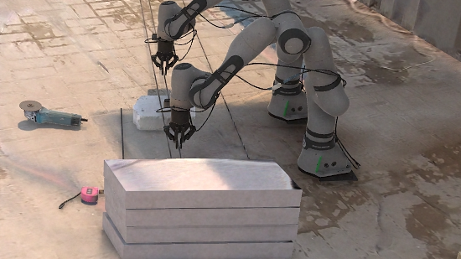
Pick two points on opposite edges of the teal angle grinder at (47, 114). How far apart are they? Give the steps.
True span ~ 27.3 cm
Opposite edges: (19, 106), (79, 125)
Span in the image = sqrt((79 - 19)**2 + (125 - 106)**2) = 63 px
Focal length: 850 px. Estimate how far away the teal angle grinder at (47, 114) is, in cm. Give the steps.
Distance from the camera = focal length * true span / span in the image = 850 * 27.3 / 63 = 368.3 cm
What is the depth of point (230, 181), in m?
2.881
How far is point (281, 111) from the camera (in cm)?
385.7
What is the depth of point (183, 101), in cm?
330.8
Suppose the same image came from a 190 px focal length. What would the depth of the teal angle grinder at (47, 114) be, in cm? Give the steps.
Distance from the camera = focal length * true span / span in the image = 190 * 27.3 / 63 = 82.3 cm
